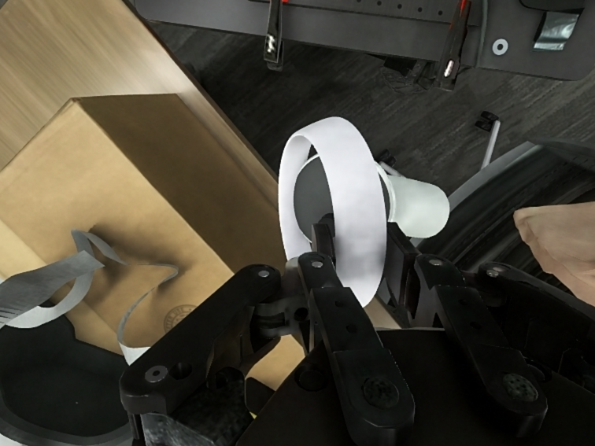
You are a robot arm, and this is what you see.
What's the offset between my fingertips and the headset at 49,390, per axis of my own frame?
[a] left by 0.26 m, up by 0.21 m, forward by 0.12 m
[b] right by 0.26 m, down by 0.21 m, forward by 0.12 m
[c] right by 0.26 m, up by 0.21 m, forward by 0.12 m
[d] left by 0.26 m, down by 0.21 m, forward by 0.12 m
[d]
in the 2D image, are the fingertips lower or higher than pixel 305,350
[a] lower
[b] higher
[b]
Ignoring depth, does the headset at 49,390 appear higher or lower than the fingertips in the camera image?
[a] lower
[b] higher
[a]
